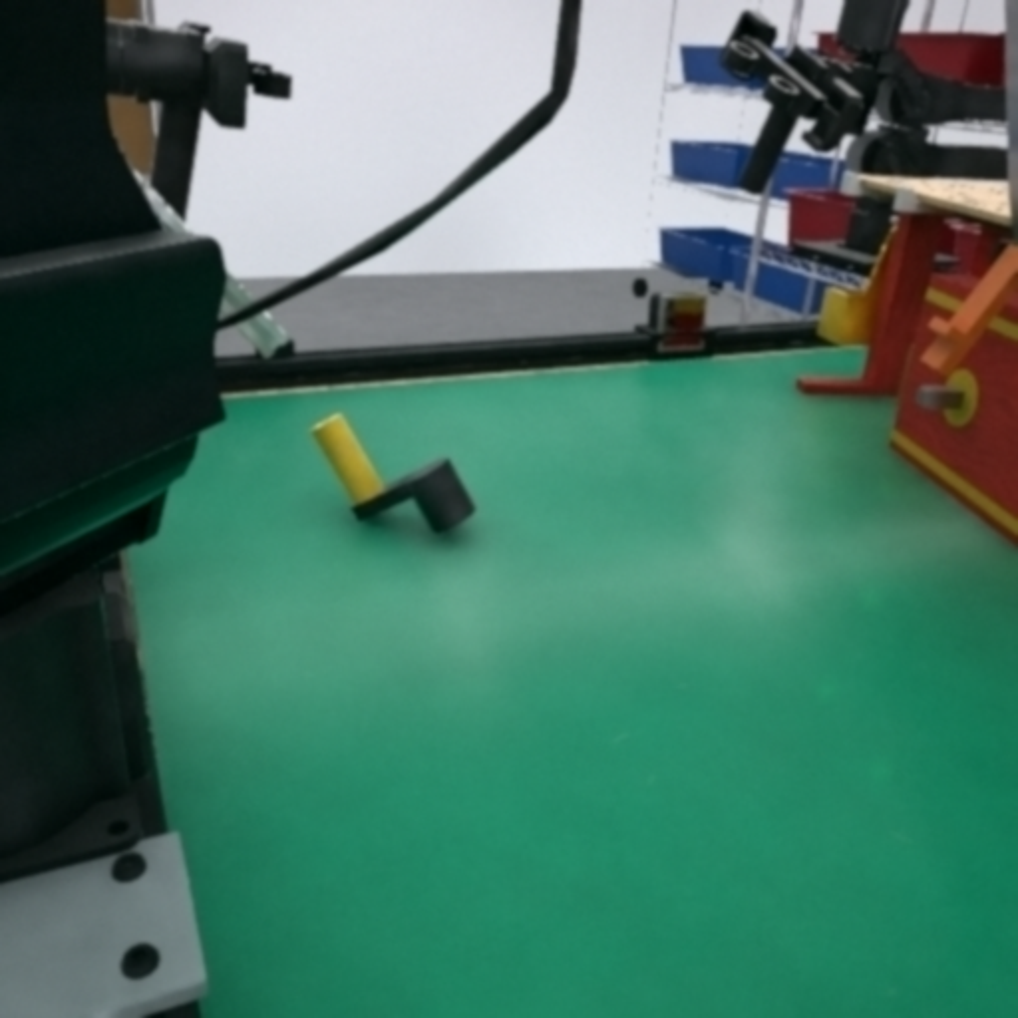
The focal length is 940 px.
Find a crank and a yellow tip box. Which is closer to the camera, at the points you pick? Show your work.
Crank: at (436, 496), depth ~ 41.0 cm
Yellow tip box: at (851, 311), depth ~ 64.7 cm
Compare the depths: 41.0 < 64.7
Closer: crank
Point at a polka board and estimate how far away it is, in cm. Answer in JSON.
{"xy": [979, 195], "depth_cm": 52.6}
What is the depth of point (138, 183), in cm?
17.5
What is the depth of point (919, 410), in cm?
53.4
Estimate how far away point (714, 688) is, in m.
0.332
